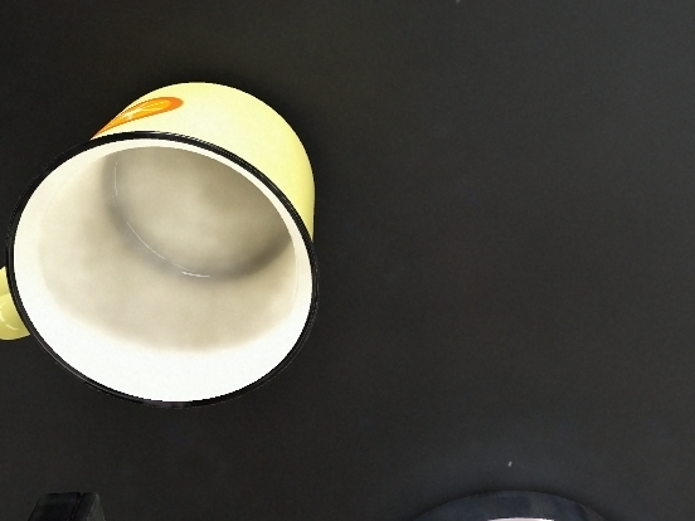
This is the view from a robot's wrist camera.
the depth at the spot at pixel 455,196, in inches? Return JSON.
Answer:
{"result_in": 12.7}
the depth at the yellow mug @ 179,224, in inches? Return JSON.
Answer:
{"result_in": 12.6}
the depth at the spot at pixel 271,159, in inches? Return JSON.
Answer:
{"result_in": 10.0}
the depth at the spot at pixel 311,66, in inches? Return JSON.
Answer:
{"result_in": 11.8}
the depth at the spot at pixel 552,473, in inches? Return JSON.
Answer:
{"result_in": 15.2}
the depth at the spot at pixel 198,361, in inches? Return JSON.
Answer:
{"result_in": 10.8}
